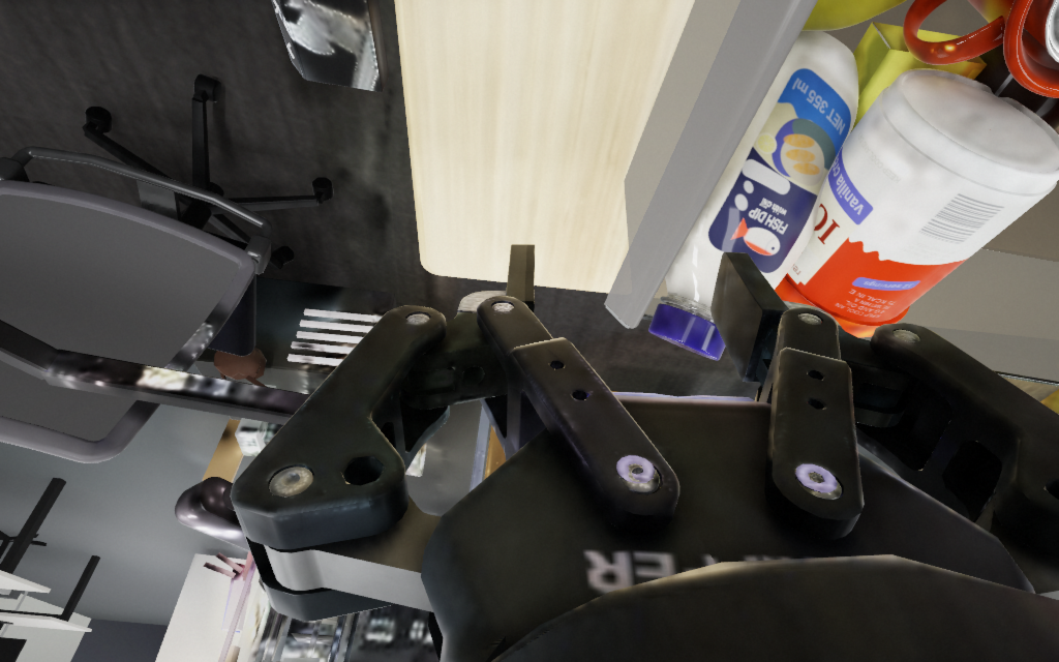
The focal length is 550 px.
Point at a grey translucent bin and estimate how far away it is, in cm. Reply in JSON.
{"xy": [721, 48], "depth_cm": 19.7}
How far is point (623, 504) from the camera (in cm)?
7.2
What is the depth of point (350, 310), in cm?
200.9
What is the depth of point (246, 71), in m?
1.417
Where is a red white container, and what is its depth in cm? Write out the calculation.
Position in the image: (896, 163)
Edge pixels: (842, 145), (980, 248)
Apparent size = √((980 - 842)² + (248 - 145)²) = 172 px
Physical size ≈ 8.0 cm
Distance = focal length × physical size / apparent size = 550 × 8.0 / 172 = 25.6 cm
